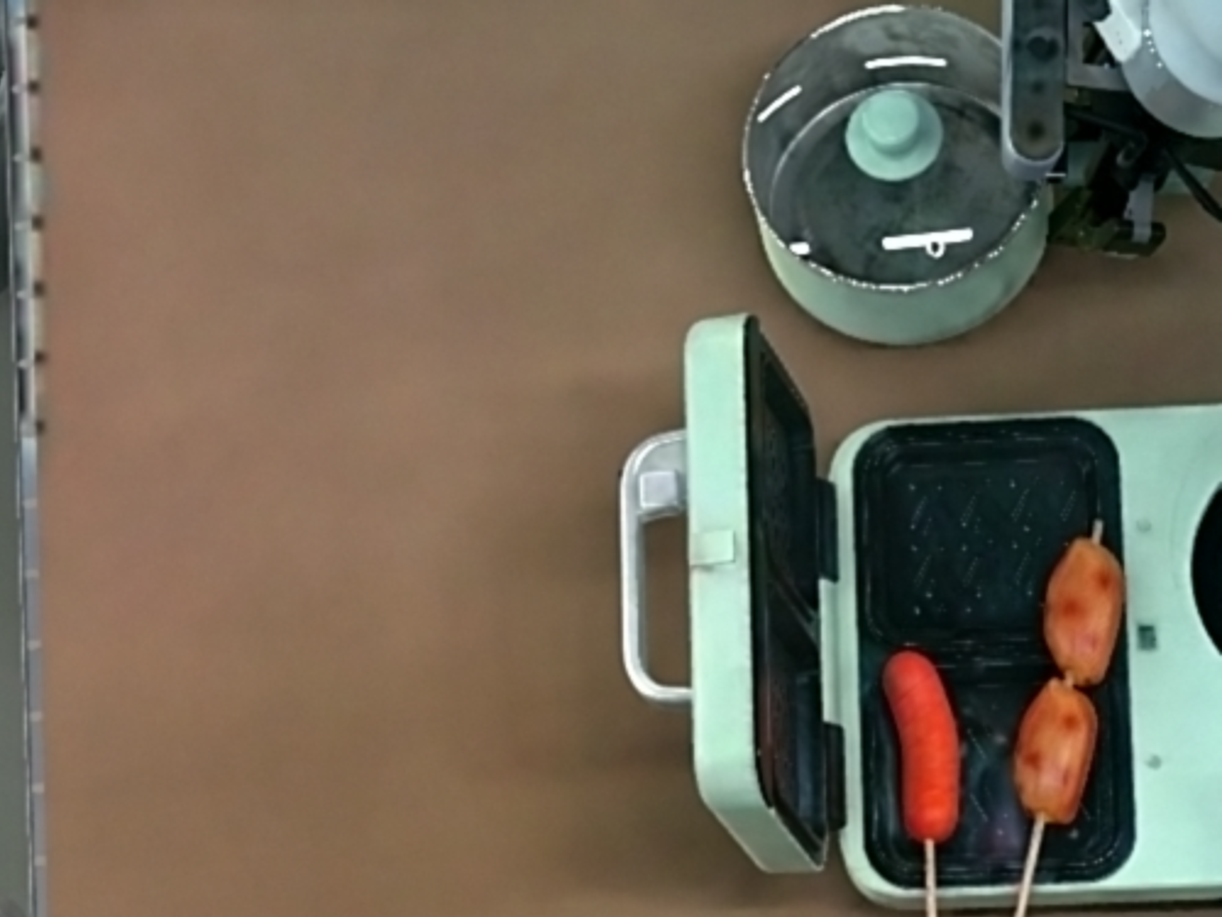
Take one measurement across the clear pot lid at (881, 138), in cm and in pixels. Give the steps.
Real size ≈ 15.7 cm
Edge pixels: (842, 15), (930, 288)
Size in the image = sqrt((930 - 842)^2 + (288 - 15)^2) = 287 px
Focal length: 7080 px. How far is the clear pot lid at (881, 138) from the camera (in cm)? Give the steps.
Depth = focal length * real size / size in the image = 7080 * 15.7 / 287 = 387.3 cm
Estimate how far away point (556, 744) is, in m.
3.710
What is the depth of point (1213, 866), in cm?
359.3
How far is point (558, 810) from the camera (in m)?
3.699
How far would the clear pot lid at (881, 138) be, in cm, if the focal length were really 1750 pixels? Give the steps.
Depth = focal length * real size / size in the image = 1750 * 15.7 / 287 = 95.7 cm
